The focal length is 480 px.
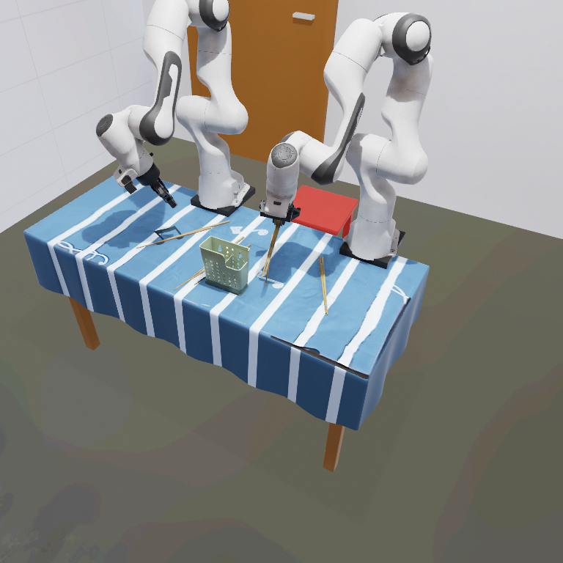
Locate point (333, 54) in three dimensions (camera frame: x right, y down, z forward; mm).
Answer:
(135, -591, 1260)

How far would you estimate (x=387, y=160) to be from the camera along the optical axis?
1.387 metres

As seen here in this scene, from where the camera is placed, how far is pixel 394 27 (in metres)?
1.222

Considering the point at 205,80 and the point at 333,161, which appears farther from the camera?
the point at 205,80

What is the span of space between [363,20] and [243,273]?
2.463 feet

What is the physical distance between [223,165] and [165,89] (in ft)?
1.359

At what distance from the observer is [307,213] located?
2.222 m

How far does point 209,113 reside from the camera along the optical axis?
159.9 centimetres

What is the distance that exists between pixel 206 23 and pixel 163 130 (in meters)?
0.356

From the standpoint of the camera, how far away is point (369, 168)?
4.707 ft

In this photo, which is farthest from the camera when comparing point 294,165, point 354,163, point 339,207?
point 339,207

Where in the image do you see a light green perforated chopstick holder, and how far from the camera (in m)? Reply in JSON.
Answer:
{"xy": [220, 269], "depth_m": 1.456}

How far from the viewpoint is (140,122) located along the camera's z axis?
1358 mm

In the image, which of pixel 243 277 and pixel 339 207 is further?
pixel 339 207

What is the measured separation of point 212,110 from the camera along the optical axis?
62.69 inches

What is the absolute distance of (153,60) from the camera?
136.4cm

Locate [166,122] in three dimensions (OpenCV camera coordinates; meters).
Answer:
(-0.325, -0.449, 1.364)

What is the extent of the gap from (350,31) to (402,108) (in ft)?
0.812
